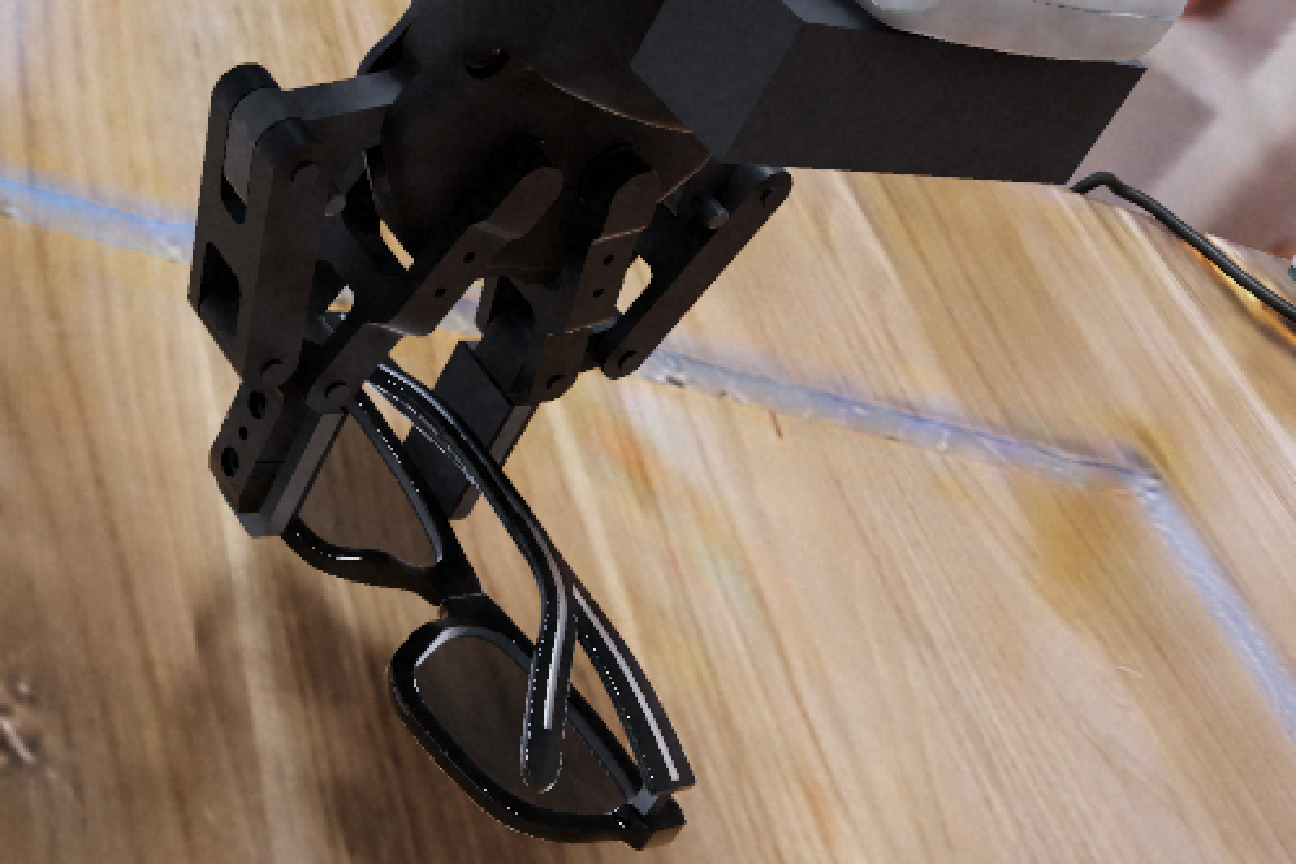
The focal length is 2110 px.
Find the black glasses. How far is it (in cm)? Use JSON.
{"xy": [467, 659], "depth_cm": 44.0}
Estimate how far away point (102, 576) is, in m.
0.477
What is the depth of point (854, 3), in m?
0.318
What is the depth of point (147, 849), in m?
0.423
